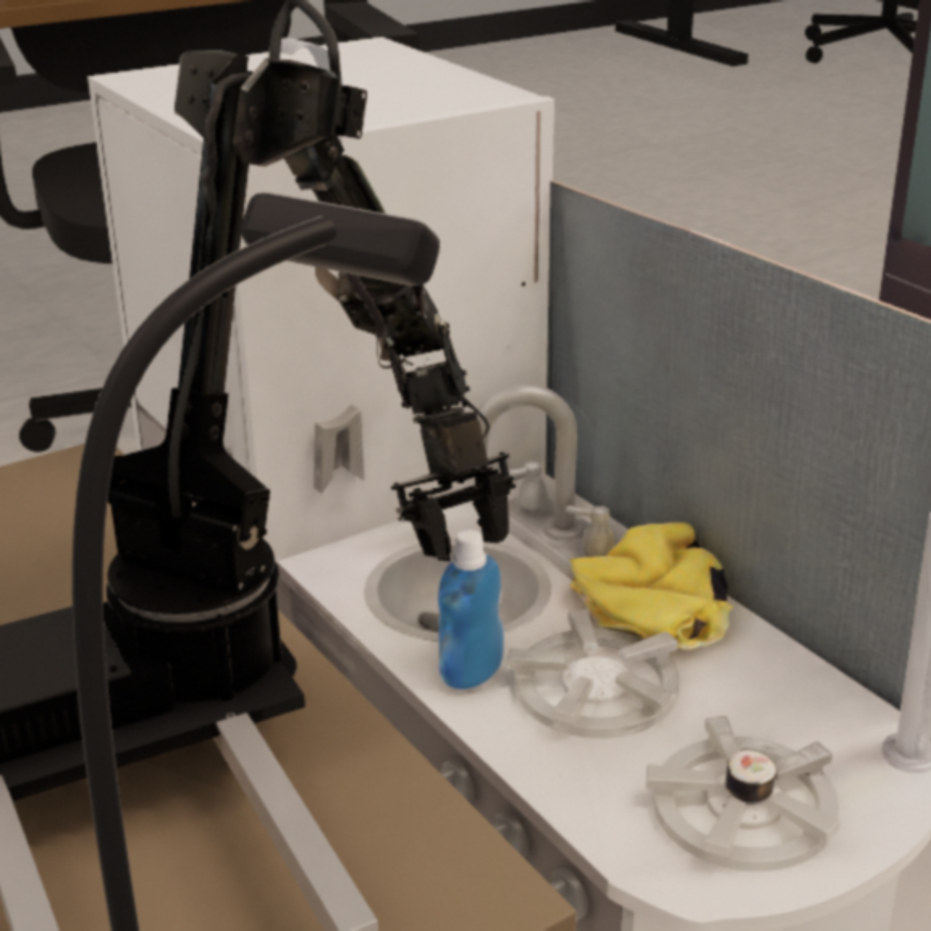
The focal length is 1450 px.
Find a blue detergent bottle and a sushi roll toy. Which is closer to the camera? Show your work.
Blue detergent bottle: pixel (482, 632), depth: about 111.5 cm
Sushi roll toy: pixel (749, 787), depth: about 99.8 cm
Compare the depths: 99.8 < 111.5
Answer: sushi roll toy
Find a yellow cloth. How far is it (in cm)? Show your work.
Location: (618, 593)
Edge pixels: (598, 623), (718, 561)
Size in pixels = sqrt((718 - 598)^2 + (623 - 561)^2) = 135 px
Actual size: about 12.0 cm
Depth = focal length * actual size / size in pixels = 1450 * 12.0 / 135 = 128.9 cm
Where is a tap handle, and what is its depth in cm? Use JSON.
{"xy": [595, 534], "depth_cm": 127.1}
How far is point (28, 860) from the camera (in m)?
0.76
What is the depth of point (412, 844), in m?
0.85
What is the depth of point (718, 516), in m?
1.24
